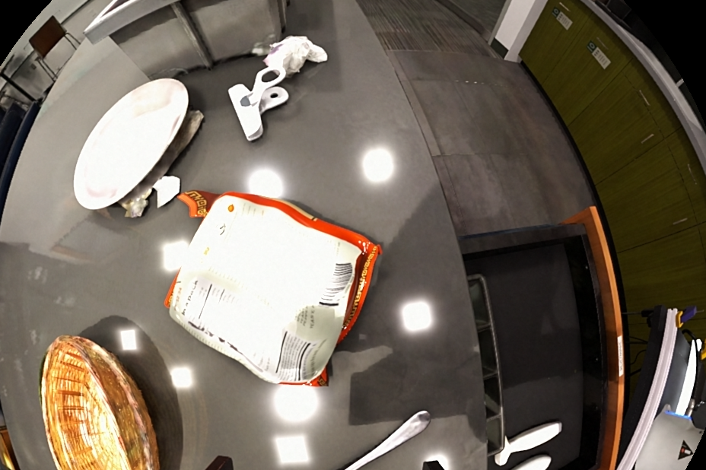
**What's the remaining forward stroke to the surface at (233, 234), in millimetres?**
92 millimetres.

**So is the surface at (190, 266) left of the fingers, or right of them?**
Left.

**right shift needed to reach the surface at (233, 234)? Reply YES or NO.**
NO.

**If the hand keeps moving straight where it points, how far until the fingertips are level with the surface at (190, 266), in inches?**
3.4 inches.

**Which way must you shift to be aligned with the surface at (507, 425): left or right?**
Right.

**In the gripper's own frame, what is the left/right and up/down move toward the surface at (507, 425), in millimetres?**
267 millimetres right and 110 millimetres down.

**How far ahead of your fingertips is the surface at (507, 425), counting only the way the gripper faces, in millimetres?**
230 millimetres.

